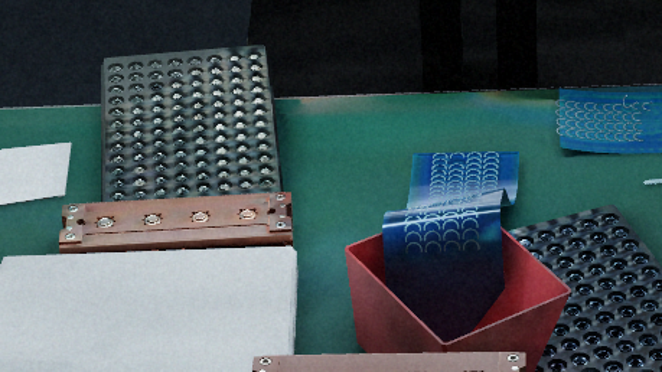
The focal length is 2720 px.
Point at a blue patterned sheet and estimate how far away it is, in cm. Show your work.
Pixel: (440, 251)
Endpoints: (382, 233), (501, 248)
Size in the image = sqrt((501 - 382)**2 + (248 - 233)**2) = 120 px
Actual size ~ 9.6 cm
Depth = focal length * actual size / size in the image = 2720 * 9.6 / 120 = 217.6 cm
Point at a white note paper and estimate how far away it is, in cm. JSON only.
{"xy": [43, 162], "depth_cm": 241.7}
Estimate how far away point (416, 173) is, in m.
2.387
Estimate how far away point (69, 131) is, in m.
2.461
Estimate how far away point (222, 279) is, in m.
2.226
